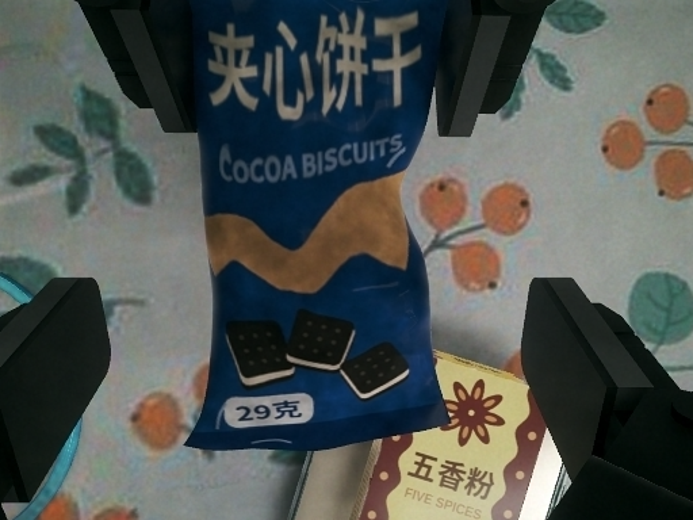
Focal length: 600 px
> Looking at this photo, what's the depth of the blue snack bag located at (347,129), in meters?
The camera is 0.125 meters from the blue snack bag located at (347,129).
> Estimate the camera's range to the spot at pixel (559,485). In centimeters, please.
25.2 centimeters.
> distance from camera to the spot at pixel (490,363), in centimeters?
Close to 26.2 centimeters.
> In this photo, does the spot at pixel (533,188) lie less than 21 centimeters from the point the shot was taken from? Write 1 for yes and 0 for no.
0
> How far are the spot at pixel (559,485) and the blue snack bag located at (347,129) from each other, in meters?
Around 0.197 meters, point to point.
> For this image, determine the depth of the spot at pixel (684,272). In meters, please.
The depth is 0.261 meters.
